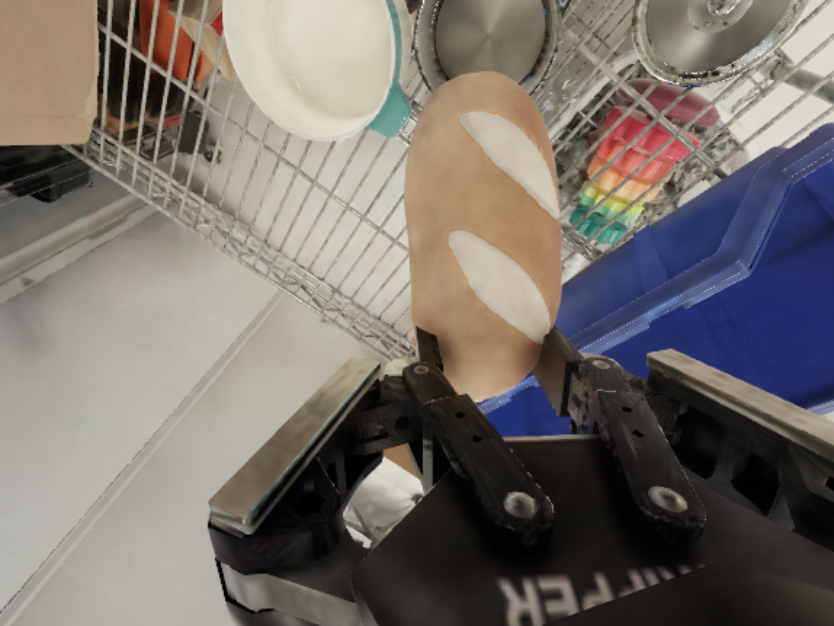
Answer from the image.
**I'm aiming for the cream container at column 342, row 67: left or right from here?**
left

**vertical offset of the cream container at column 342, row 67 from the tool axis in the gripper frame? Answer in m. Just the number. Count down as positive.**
-0.142

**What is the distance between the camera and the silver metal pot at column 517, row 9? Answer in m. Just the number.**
0.285

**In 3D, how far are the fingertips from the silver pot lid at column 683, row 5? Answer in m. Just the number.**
0.267

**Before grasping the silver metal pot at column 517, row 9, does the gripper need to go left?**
No

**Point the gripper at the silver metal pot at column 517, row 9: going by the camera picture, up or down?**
up

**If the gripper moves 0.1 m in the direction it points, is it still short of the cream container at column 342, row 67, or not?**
Yes

